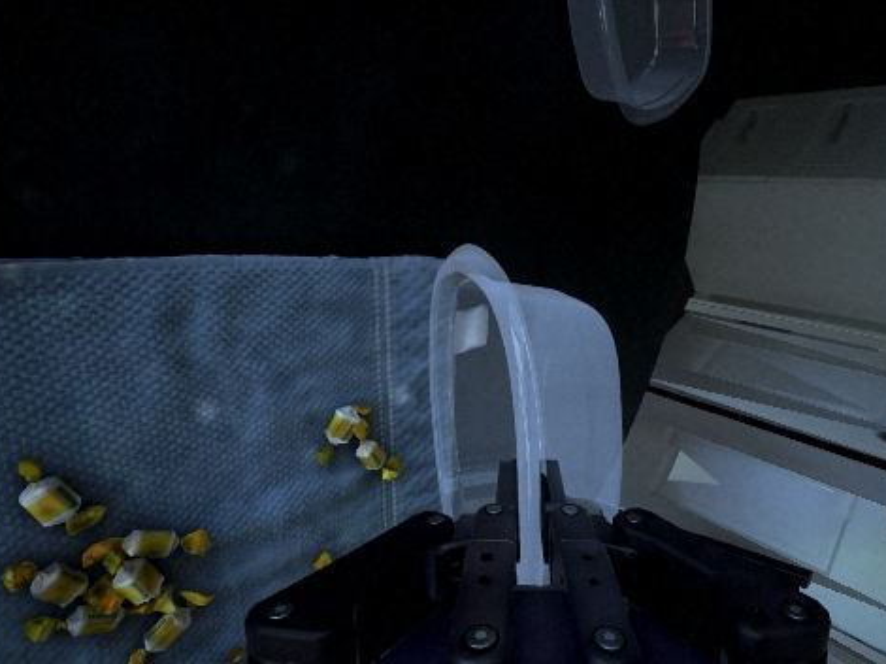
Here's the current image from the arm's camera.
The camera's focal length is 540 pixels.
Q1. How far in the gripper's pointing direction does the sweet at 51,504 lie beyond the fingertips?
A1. Ignoring sideways offset, the sweet at 51,504 is ahead of the fingertips along the tool axis by 0.044 metres.

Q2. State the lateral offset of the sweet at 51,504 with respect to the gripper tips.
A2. For the fingers to line up with the sweet at 51,504, the hand should shift 0.227 metres left.

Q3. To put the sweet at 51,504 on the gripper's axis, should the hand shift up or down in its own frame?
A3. In gripper coordinates, the vertical direction toward the sweet at 51,504 is down.

